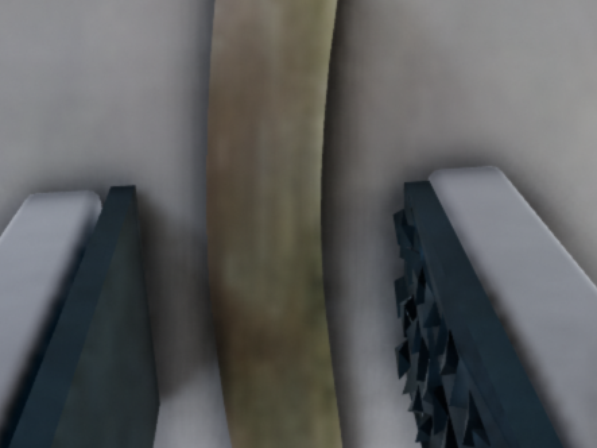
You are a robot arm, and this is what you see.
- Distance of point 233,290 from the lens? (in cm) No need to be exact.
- That's 9 cm.
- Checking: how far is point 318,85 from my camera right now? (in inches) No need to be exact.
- Maybe 3 in.
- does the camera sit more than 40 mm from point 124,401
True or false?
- True
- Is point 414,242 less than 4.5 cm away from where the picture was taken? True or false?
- False
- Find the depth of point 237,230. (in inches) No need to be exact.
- Point 237,230 sits about 3 in away.
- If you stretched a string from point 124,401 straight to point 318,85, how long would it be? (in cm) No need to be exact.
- My estimate is 3 cm.
